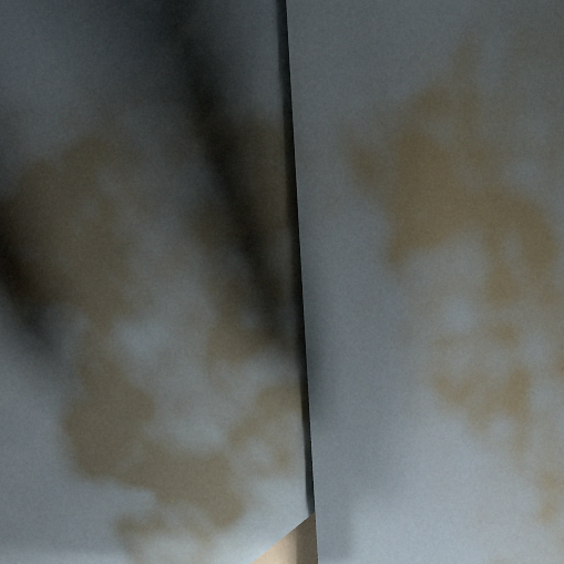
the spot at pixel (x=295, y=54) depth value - 7.9 cm
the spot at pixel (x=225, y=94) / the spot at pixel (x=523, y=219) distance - 4.2 cm
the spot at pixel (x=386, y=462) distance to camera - 10.1 cm
